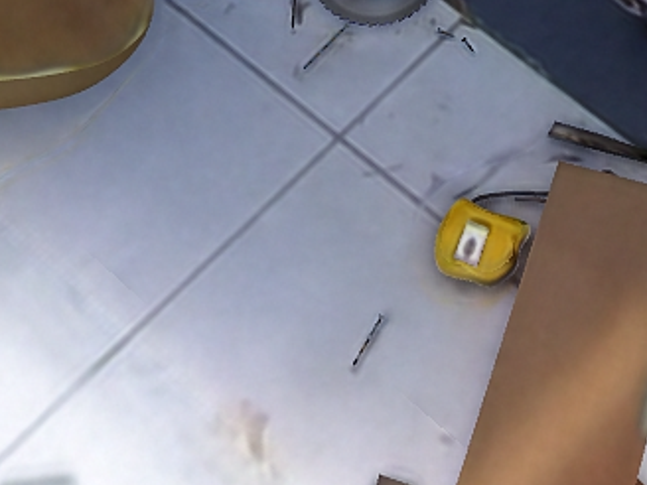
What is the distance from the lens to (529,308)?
1.135m

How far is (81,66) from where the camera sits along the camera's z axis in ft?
4.205

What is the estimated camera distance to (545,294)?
1.138 metres

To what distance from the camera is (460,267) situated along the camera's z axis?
1173mm

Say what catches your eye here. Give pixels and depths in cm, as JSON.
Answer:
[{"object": "yellow tape measure", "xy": [458, 243], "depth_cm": 118.2}, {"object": "long flat brown board", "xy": [604, 257], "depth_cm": 114.3}]

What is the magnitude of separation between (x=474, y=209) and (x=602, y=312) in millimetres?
145

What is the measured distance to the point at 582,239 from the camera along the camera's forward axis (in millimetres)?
1152

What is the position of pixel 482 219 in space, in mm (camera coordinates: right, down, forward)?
(134, -20, 1188)

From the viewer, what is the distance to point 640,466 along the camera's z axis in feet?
3.510

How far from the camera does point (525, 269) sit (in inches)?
45.24

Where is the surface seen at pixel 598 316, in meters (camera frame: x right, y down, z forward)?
(0.222, 0.059, 1.124)

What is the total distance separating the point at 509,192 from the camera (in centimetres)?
121.5
